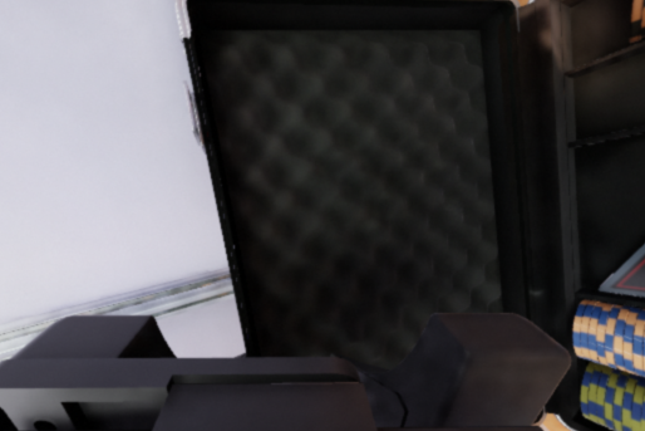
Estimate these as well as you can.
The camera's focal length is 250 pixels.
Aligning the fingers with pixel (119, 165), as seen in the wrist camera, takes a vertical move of 10.4 cm up.
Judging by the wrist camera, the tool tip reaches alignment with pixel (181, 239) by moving up.
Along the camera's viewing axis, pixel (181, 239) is 25.2 cm out.
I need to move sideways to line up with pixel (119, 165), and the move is 12.0 cm to the left.
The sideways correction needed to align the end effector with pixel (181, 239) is 10.9 cm to the left.
